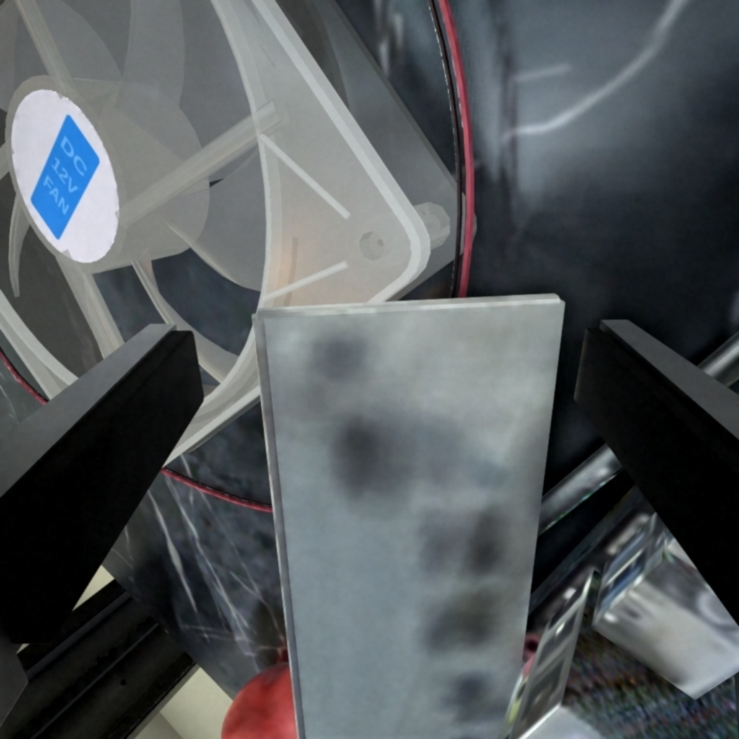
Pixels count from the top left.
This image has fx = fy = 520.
1. Is point (310, 480) more than 17 centimeters from where the picture was taken?
no
2. So how far away from us is point (85, 162) in this picture? Tell me briefly.
Point (85, 162) sits 10.4 centimeters from the camera.
3. Give me the range from the camera to point (613, 631). Tell me briefly.
From where the picture was taken, point (613, 631) is about 8.2 centimeters away.
4. camera to point (100, 433) distance pls
Tell me briefly.
The estimated depth of point (100, 433) from the camera is 5.3 centimeters.
5. What's the depth of point (227, 718) in this frame? Tell me briefly.
Point (227, 718) is at a depth of 17.3 centimeters.
6. Along the viewing direction, how far away is point (465, 509)? Tell me briefly.
Measured from the camera, point (465, 509) is 9.5 centimeters away.
7. Range to point (296, 678)? Tell me briefly.
Along the camera's viewing axis, point (296, 678) is 10.7 centimeters out.
